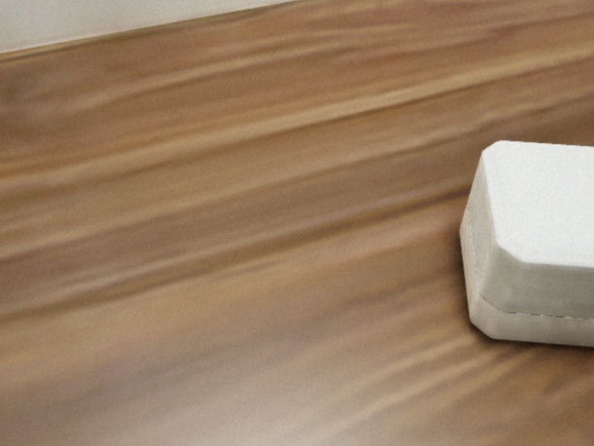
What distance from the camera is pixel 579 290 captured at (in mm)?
189

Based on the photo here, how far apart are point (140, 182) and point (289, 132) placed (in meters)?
0.065

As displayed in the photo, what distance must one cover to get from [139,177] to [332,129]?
0.082 meters

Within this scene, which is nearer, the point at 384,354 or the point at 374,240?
the point at 384,354

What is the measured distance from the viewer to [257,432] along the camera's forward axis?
0.187 metres

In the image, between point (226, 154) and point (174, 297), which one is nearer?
point (174, 297)

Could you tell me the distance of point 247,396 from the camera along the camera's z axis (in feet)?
0.639

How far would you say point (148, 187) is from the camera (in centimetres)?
25.5

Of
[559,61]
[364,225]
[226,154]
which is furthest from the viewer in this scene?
[559,61]

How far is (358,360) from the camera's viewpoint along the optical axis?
20.4 cm

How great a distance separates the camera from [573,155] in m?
0.209

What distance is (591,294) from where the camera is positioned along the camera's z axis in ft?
0.622

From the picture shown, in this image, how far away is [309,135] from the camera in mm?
279

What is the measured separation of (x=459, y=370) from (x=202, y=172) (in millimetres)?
121

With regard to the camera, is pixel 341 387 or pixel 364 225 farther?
pixel 364 225

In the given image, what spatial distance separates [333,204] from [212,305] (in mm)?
62

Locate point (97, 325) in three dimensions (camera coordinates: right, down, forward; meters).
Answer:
(-0.062, 0.032, 0.211)

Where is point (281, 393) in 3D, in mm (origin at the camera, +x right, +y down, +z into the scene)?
(-5, 49, 196)

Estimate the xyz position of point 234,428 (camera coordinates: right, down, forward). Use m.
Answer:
(-0.017, 0.057, 0.188)

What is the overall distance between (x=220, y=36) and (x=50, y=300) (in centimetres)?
16.8

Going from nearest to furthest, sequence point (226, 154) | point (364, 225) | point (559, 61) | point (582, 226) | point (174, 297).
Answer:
point (582, 226) → point (174, 297) → point (364, 225) → point (226, 154) → point (559, 61)

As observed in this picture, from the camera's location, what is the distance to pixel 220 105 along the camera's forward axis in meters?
0.291
